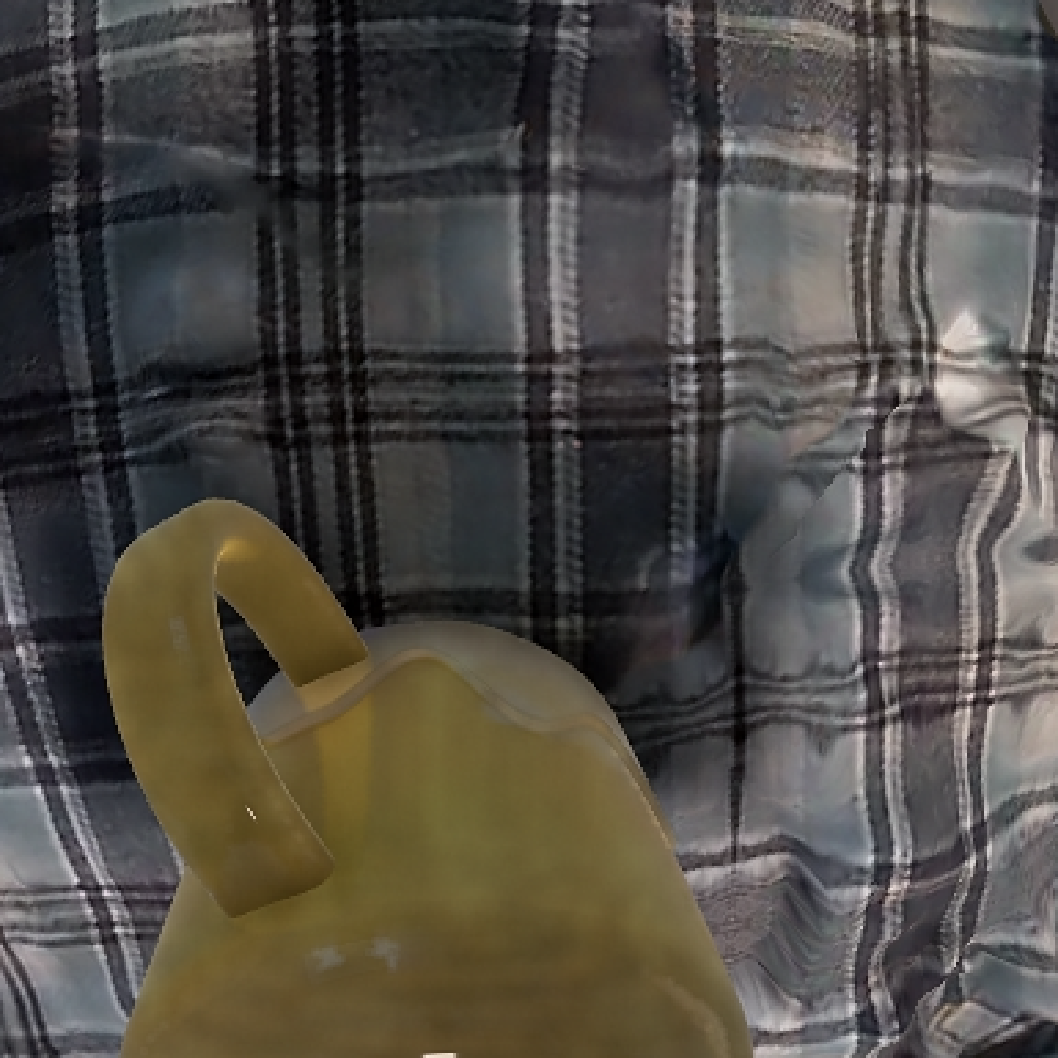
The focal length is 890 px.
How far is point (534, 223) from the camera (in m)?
0.133
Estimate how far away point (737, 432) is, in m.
0.141
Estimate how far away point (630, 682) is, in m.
0.162
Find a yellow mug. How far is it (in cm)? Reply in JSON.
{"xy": [449, 998], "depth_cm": 8.2}
